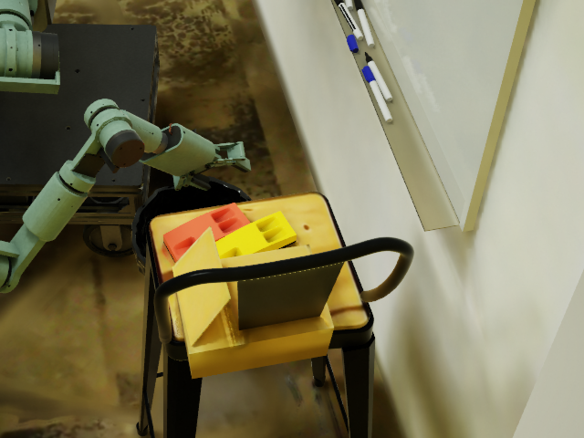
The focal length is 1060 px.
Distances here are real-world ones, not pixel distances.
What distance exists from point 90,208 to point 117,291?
274 millimetres

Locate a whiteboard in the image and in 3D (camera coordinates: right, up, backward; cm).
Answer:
(437, 58), at (23.0, 25.3, -167.9)

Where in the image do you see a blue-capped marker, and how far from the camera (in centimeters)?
[371,82], 189.4 centimeters

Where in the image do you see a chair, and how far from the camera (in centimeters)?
(274, 282), 139.2 centimeters

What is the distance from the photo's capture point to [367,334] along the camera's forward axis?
1689 mm

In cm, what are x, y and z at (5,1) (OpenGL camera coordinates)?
(-50.6, 38.4, -187.3)

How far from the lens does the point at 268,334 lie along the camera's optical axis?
1.536 m

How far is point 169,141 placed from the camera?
174.9 centimetres

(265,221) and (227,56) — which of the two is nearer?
(265,221)

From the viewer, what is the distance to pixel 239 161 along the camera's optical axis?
1.855 metres

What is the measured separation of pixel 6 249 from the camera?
167.4 cm

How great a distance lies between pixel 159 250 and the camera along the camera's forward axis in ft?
5.715

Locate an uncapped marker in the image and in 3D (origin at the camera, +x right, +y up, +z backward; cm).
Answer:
(388,97), at (16.9, 21.4, -187.1)

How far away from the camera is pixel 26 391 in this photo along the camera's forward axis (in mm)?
2407

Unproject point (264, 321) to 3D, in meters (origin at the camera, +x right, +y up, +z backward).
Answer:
(-0.040, -0.147, -1.527)

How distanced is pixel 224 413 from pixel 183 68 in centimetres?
113.2

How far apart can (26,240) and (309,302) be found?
1.621 feet

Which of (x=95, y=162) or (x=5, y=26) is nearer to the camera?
(x=95, y=162)

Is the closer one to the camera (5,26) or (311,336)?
(311,336)

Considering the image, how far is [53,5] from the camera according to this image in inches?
84.21

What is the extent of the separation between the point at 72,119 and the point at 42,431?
705 mm
